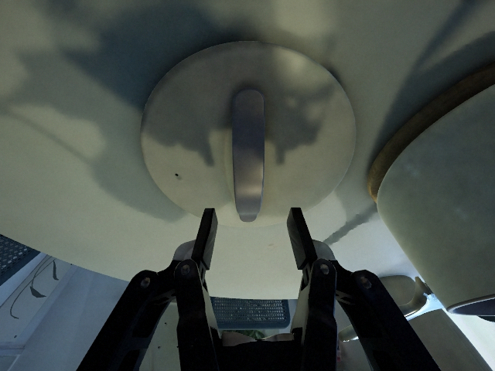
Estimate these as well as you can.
**Question:** Camera view: the cream saucepan lid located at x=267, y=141 left or right of the gripper? Reply in plain English.
**Answer:** The cream saucepan lid? right.

**Question:** how much left or right till im lined up with point x=50, y=243
Report lengths in centimetres. Reply in plain English.
**Answer:** It's 38.0 centimeters to the left.

**Question:** If the gripper moves 9 centimeters in the direction it points, is it still short of the cream saucepan lid, or not?
**Answer:** nope

**Question:** Sideways, where's point x=148, y=248 compared to the fingertips (centimetres)? Reply in plain English.
**Answer:** About 20.5 centimeters to the left.

**Question:** Compared with the jaws, is point x=367, y=69 on the left or the right? Reply in plain English.
**Answer:** Right, judging by the image.

**Question:** Along the viewing direction, how far away is point x=367, y=69 (centimetres)? Reply in plain English.
**Answer:** Roughly 11.1 centimeters from the viewpoint.

